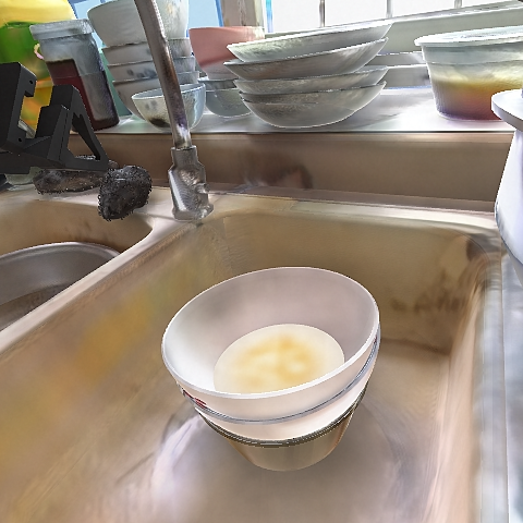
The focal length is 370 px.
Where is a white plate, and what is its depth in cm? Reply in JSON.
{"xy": [291, 64], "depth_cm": 38.2}
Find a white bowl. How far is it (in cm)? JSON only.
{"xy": [220, 352], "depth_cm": 32.0}
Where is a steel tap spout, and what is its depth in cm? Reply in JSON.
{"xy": [149, 26], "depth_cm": 34.8}
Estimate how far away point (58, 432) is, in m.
0.293
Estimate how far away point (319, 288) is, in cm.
33.7
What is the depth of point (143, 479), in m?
0.299
